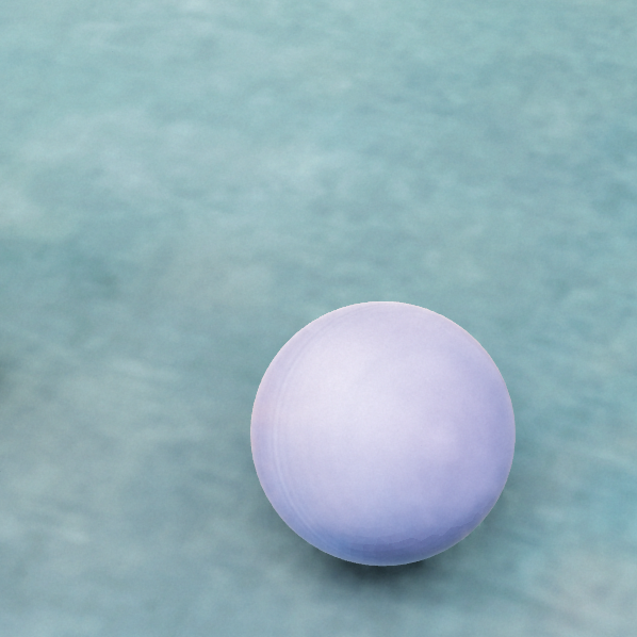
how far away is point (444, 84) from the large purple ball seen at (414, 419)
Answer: roughly 221 mm
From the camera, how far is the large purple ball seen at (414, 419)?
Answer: roughly 331 mm
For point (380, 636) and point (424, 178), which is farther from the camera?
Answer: point (424, 178)
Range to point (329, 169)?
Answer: roughly 494 mm
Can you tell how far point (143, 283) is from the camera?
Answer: roughly 459 mm
